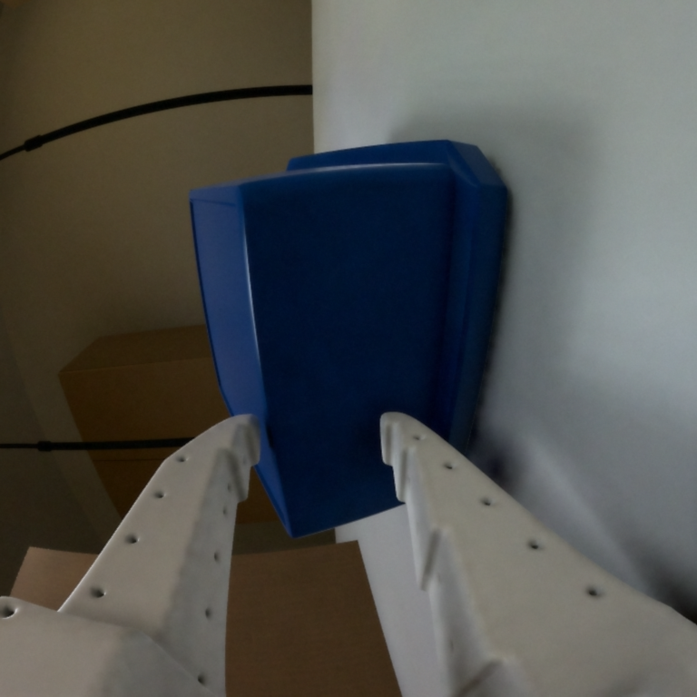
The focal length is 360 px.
What's the difference between how far pixel (x=393, y=220) is and how far pixel (x=649, y=74) is from the camera? Give it in centimeters. No need to be exact. Digits only.
Answer:
4
Depth check: which is nearer the camera, the blue box near (x=392, y=248) or pixel (x=99, y=190)?
Answer:
blue box near (x=392, y=248)
Along the viewing direction, how far away is pixel (x=326, y=439)? Give it in centimeters. No need to be exact. Digits only.
Answer:
8
